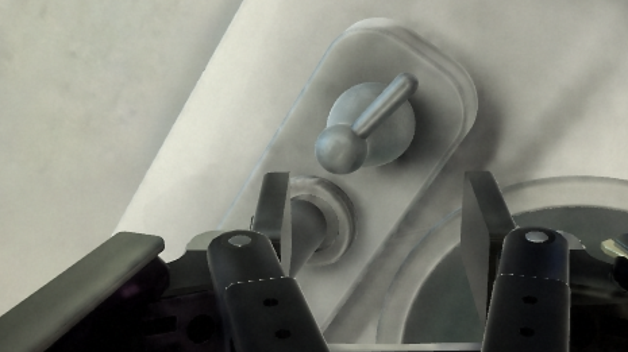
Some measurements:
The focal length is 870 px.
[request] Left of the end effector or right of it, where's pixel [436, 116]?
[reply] For pixel [436, 116], it's right.
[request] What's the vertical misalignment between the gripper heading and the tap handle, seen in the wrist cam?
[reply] 0.7 centimetres up.
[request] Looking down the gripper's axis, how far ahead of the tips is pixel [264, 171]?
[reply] 11.4 centimetres in the pointing direction.
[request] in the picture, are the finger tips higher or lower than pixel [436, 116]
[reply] The finger tips are lower in the picture.
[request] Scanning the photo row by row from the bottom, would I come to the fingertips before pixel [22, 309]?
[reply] No.
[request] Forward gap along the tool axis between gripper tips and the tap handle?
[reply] 5.6 centimetres forward.
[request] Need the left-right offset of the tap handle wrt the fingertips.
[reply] Should be 0.5 centimetres right.
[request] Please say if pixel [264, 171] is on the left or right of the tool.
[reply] My answer: left.
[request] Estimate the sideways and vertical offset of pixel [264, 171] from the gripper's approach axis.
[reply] You'd move 3.7 centimetres left and 3.5 centimetres down.
